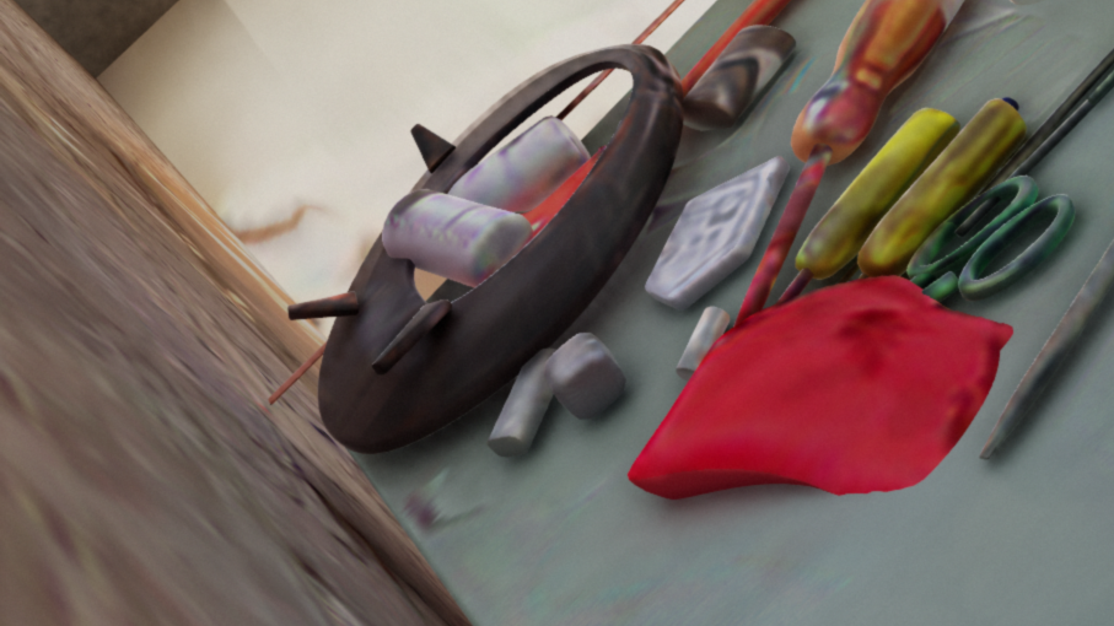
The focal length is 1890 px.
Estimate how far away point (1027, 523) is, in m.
0.551
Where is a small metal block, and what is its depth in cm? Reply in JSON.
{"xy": [572, 368], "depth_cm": 72.2}
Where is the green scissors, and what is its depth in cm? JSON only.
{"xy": [934, 278], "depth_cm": 65.0}
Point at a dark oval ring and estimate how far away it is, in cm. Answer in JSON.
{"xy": [434, 378], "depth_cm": 79.1}
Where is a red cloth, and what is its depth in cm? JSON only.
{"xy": [825, 381], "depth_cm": 63.2}
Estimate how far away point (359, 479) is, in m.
1.061
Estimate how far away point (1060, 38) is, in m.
0.706
